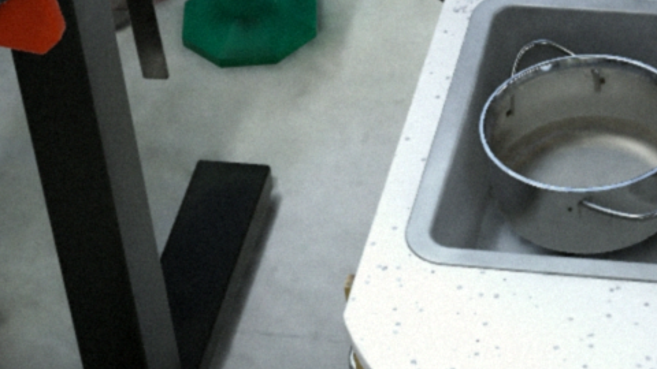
Input: How far is the green stand @ <221, 25> from me, looking through this camera, in metres? Round it.
Output: 2.8 metres
Input: Could you work out the distance between the silver pot @ <604, 171> and the spot at pixel <169, 226>, in metres? Round it.
Output: 0.8 metres
Input: Taking the silver pot @ <604, 171> as the closer one, how much farther is the spot at pixel <166, 44>, in metres? Round it.
Output: 0.9 metres
